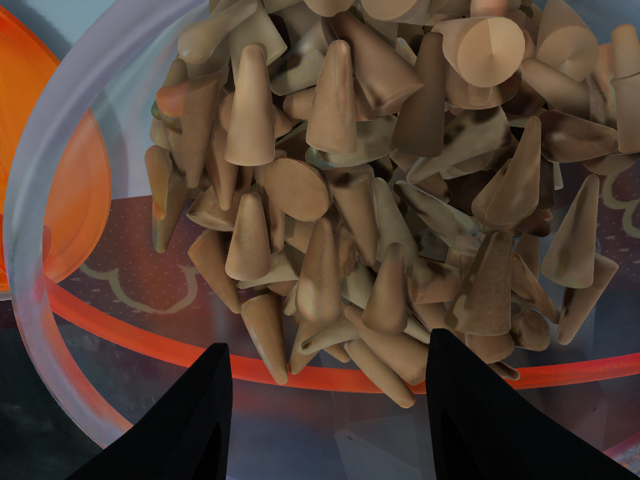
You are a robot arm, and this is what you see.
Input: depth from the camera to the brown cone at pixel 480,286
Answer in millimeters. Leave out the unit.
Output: 207
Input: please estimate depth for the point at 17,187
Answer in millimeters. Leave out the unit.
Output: 132
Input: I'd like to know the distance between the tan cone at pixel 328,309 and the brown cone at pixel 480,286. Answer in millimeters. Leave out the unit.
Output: 58
